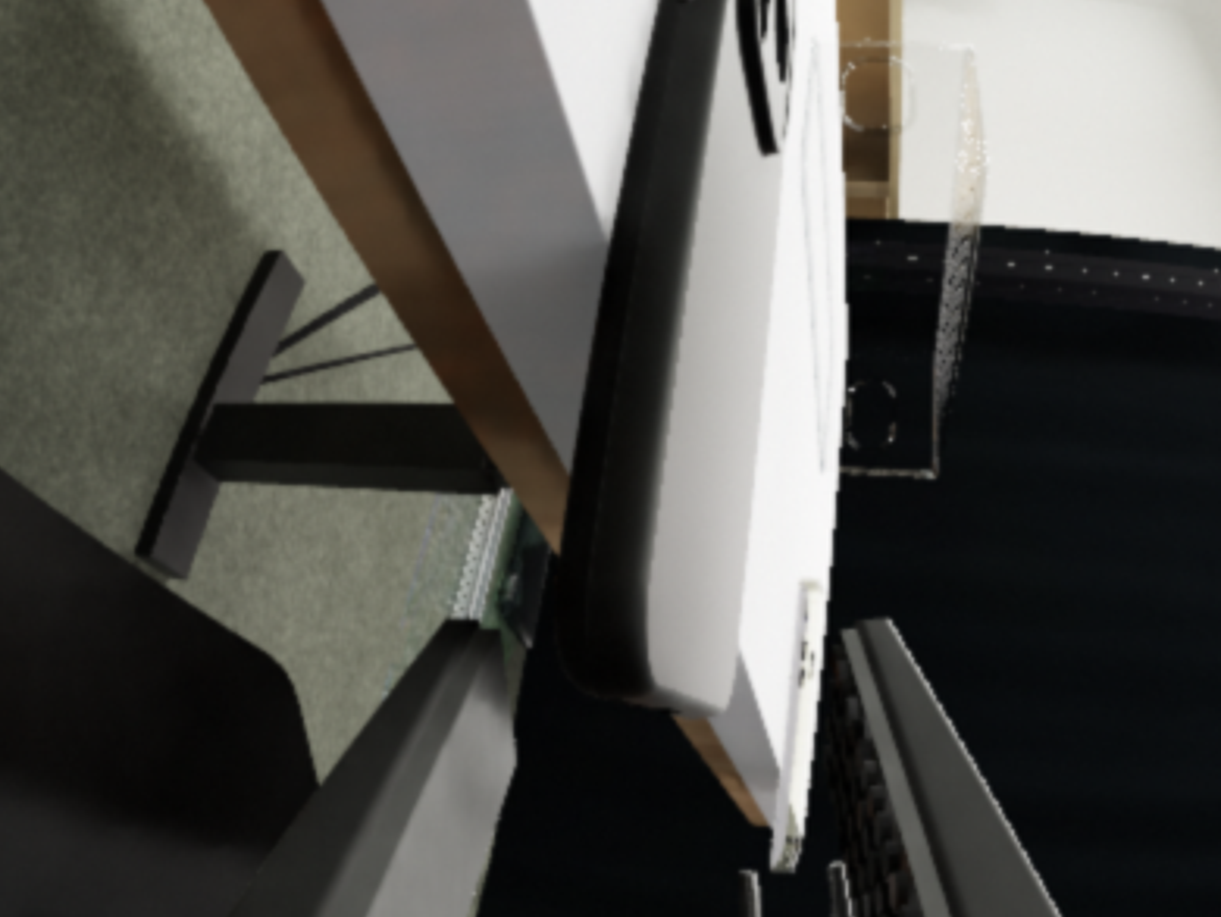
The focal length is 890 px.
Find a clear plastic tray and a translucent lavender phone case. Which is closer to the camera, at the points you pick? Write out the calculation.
Clear plastic tray: at (906, 280), depth ≈ 37.9 cm
Translucent lavender phone case: at (799, 693), depth ≈ 42.1 cm
Compare the depths: 37.9 < 42.1
Answer: clear plastic tray
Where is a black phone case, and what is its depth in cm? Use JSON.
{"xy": [709, 323], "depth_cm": 11.9}
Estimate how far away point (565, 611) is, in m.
0.096
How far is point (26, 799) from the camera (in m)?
0.270
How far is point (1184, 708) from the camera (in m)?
1.578
